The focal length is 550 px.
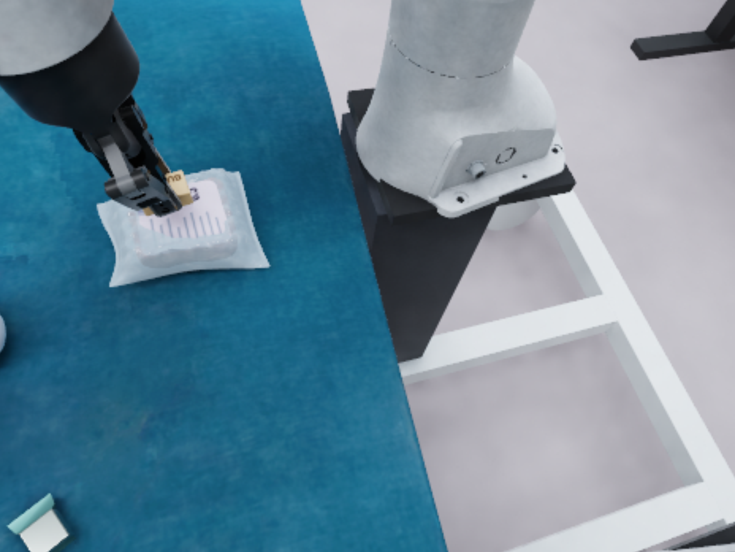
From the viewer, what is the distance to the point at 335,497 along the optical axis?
418 millimetres

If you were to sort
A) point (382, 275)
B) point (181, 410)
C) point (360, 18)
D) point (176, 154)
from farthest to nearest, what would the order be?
point (360, 18) > point (382, 275) > point (176, 154) > point (181, 410)

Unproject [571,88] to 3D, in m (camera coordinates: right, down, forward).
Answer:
(0.651, -0.600, 1.727)

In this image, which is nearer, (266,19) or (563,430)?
(266,19)

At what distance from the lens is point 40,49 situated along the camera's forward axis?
0.896ft

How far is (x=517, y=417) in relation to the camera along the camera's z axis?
120.0 centimetres

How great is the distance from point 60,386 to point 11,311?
82 mm

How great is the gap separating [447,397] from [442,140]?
2.725 feet

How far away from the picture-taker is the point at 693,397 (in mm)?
1259

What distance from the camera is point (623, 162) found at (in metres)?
1.593

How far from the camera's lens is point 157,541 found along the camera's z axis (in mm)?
395

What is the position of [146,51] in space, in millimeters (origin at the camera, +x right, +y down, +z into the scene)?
(-248, -252, 622)

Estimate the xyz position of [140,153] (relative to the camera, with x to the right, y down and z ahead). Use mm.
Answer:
(-160, -87, 391)

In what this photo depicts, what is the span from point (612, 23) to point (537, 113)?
68.41 inches

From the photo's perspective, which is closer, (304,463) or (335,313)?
(304,463)

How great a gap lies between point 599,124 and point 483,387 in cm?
95.0

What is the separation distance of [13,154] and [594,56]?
5.902ft

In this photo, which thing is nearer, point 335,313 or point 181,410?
point 181,410

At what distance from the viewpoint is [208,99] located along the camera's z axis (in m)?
0.597

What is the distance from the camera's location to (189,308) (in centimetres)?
48.0

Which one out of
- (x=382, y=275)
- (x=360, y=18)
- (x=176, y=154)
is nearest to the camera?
(x=176, y=154)

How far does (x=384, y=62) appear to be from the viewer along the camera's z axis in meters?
0.478

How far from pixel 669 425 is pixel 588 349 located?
307 millimetres
